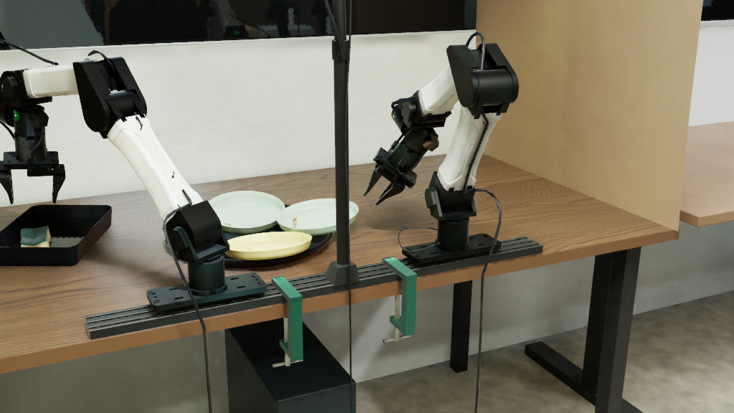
* **the spot at (684, 196) vs the yellow plate @ (285, 244) closest:** The yellow plate @ (285, 244)
* **straight-line distance the yellow plate @ (285, 244) to the spot at (578, 3):** 0.96 meters
* **camera-to-spot at (321, 328) distance:** 2.43 meters
* **camera range to the spot at (578, 3):** 1.94 meters
